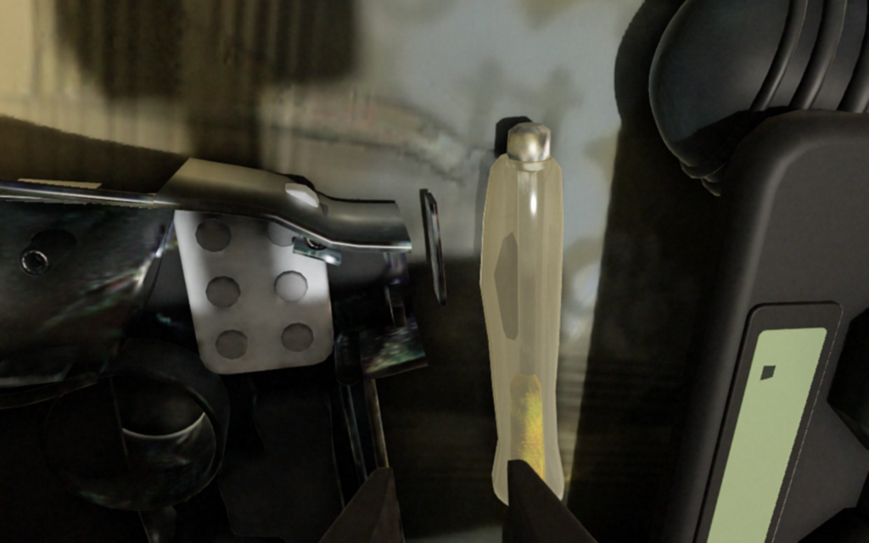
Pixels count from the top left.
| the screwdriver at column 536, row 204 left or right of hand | Right |
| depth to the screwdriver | 110 millimetres |
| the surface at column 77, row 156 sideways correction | Left 63 millimetres |
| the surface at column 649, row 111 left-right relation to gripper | Right |
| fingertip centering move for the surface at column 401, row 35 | Left 8 millimetres / up 73 millimetres |
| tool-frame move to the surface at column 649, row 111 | Right 37 millimetres / up 59 millimetres / forward 33 millimetres |
